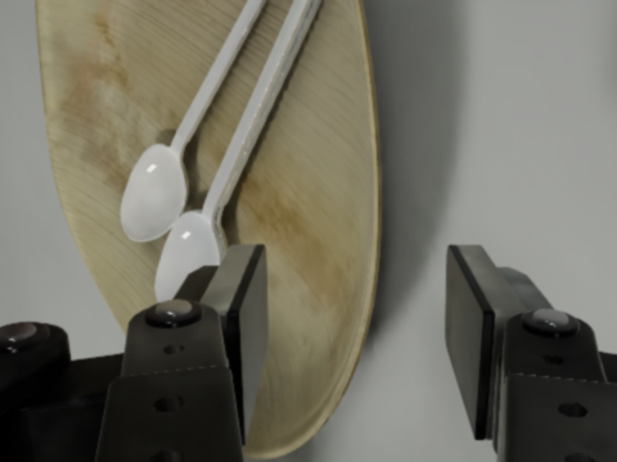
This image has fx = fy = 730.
Does the white plastic spoon at pixel x=166, y=189 lie beyond 830mm of the camera?
Answer:
No.
how far is it point x=84, y=216 to the white plastic spoon at pixel x=166, y=189
Use mm. Digits only.
Answer:
62
Quick sanity check: point x=84, y=216 more than 850mm out from the camera?
Answer:
No.
